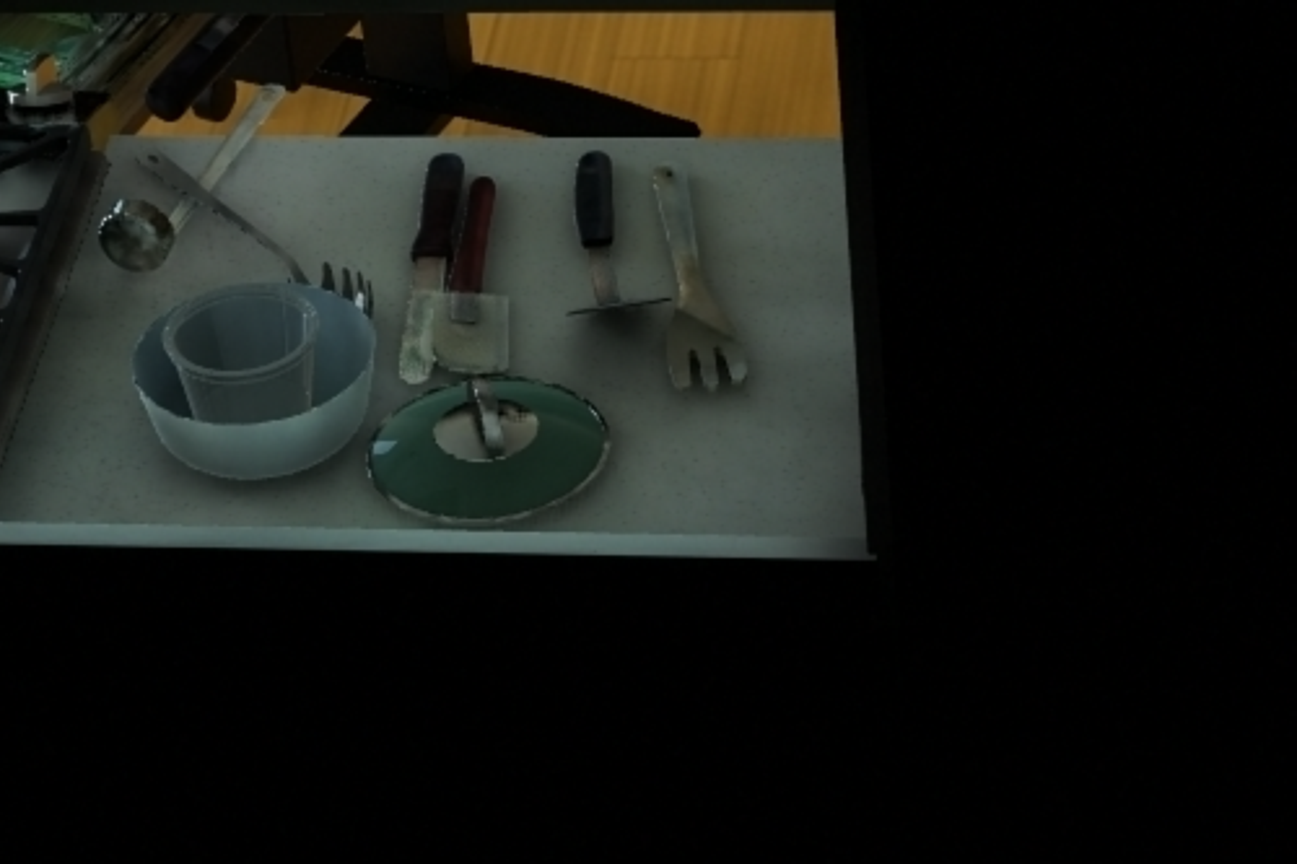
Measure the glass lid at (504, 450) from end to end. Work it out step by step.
Actual size ≈ 17.4 cm
Edges: (368, 450), (609, 450)
Apparent size = 609 - 368 = 241 px
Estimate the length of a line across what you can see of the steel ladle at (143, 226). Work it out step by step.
Actual size ≈ 5.6 cm
Edges: (110, 207), (175, 244)
Apparent size = √((175 - 110)² + (244 - 207)²) = 75 px
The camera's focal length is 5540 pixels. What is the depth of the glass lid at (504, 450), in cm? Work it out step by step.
Distance = focal length · actual size / apparent size = 5540 · 17.4 / 241 = 400.0 cm
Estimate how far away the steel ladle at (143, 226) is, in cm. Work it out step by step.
Distance = focal length · actual size / apparent size = 5540 · 5.6 / 75 = 413.7 cm
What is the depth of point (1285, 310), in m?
3.512
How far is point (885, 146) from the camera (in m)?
3.534
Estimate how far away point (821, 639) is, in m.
3.702
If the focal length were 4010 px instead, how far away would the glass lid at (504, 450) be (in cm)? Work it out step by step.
Distance = focal length · actual size / apparent size = 4010 · 17.4 / 241 = 289.5 cm
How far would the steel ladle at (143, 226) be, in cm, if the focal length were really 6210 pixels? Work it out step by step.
Distance = focal length · actual size / apparent size = 6210 · 5.6 / 75 = 463.7 cm
